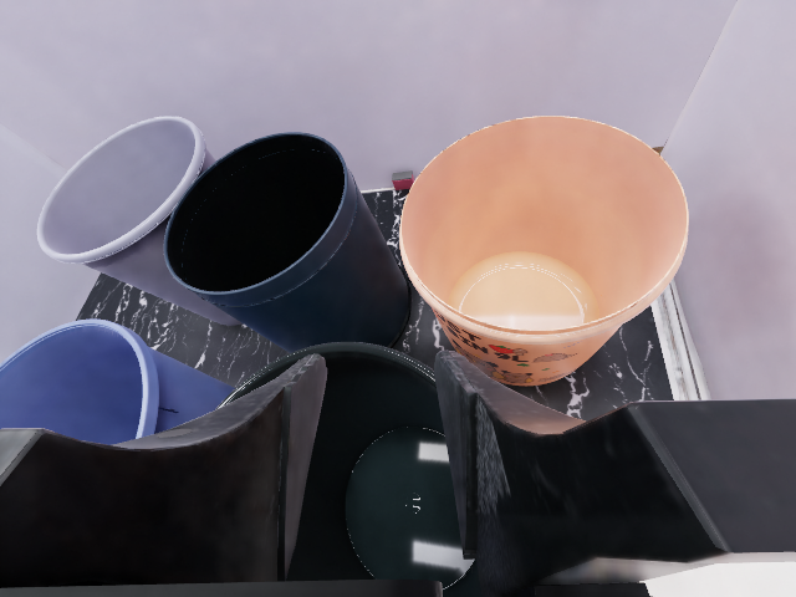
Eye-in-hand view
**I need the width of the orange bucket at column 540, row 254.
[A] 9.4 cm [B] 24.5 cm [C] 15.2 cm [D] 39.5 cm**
B

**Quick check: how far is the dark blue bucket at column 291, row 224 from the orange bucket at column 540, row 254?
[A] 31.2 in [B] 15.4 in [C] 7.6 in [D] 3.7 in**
B

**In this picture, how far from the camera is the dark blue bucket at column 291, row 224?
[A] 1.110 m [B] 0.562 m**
B

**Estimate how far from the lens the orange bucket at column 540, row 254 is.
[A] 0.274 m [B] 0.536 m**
B

